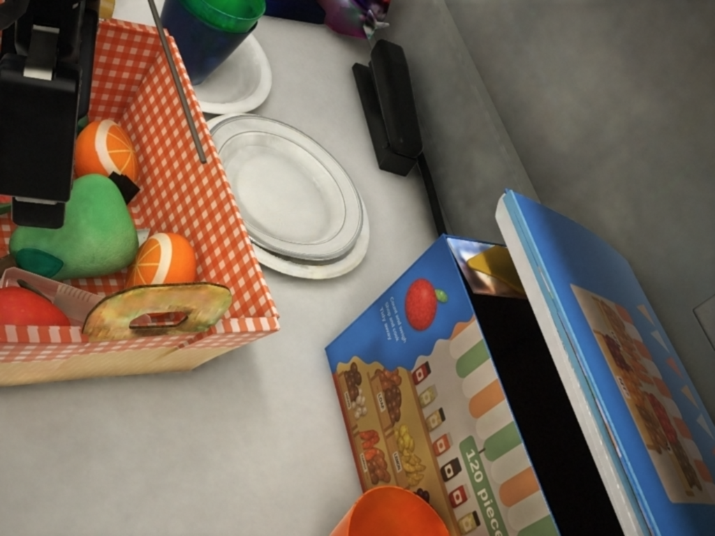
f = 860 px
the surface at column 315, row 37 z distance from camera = 0.95 m
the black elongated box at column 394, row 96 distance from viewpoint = 0.87 m
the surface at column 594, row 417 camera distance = 0.46 m
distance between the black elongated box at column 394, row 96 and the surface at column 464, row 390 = 0.42 m
